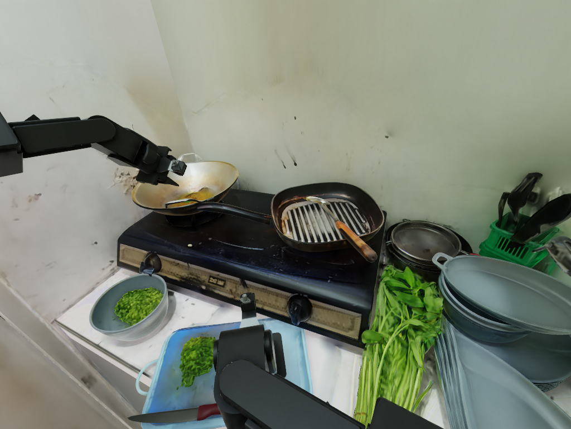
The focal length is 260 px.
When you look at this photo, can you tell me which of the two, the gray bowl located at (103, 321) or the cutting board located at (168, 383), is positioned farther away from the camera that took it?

the gray bowl

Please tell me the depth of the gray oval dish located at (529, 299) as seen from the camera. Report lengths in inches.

about 18.0 in

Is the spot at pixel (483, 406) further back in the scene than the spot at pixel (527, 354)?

no

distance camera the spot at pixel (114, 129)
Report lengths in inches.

about 20.5 in

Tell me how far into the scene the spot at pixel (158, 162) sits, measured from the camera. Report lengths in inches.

about 24.8 in

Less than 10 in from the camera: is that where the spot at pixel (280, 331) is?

no

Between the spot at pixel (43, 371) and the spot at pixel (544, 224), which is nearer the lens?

the spot at pixel (544, 224)

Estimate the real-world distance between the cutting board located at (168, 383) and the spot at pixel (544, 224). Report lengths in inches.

about 28.9 in

